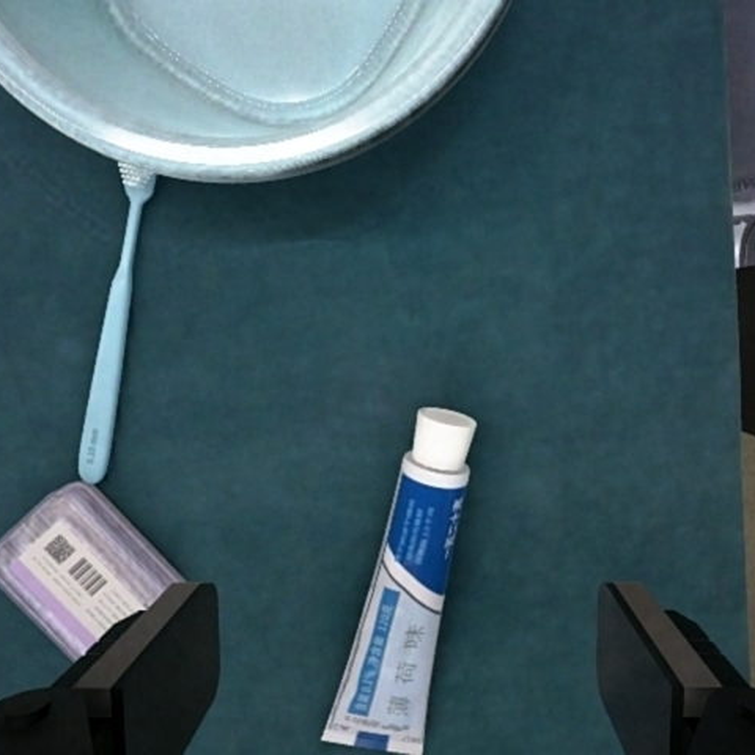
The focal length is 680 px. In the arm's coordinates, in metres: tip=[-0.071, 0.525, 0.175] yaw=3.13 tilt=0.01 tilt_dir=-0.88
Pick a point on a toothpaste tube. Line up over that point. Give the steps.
Toothpaste tube: pixel (397, 713)
Where the gripper would land: (427, 432)
Gap right in the picture ≈ -0.017 m
Gap up in the picture ≈ -0.162 m
Picture right, in the arm's axes = (cos(yaw), sin(yaw)) = (cos(3.13), sin(3.13)) = (-1.000, 0.012)
Picture up, in the arm's axes = (-sin(yaw), cos(yaw)) = (-0.012, -1.000)
Move = gap right × picture right + gap up × picture up = -0.017 × (-1.000, 0.012) + (-0.162) × (-0.012, -1.000) = (0.019, 0.162) m
New position = tip + move = (-0.071, 0.525) + (0.019, 0.162) = (-0.052, 0.687) m
Distance to move = √(0.019² + 0.162²) = 0.163 m
Lined up already (within 0.02 m)? 0.163 ≥ 0.02, so no
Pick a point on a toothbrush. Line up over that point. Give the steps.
Toothbrush: pixel (93, 447)
Where the gripper would land: (427, 432)
Gap right in the picture ≈ -0.184 m
Gap up in the picture ≈ -0.014 m
Picture right, in the arm's axes = (cos(yaw), sin(yaw)) = (cos(3.13), sin(3.13)) = (-1.000, 0.012)
Picture up, in the arm's axes = (-sin(yaw), cos(yaw)) = (-0.012, -1.000)
Move = gap right × picture right + gap up × picture up = -0.184 × (-1.000, 0.012) + (-0.014) × (-0.012, -1.000) = (0.184, 0.012) m
New position = tip + move = (-0.071, 0.525) + (0.184, 0.012) = (0.113, 0.537) m
Distance to move = √(0.184² + 0.012²) = 0.184 m
Lined up already (within 0.02 m)? 0.184 ≥ 0.02, so no
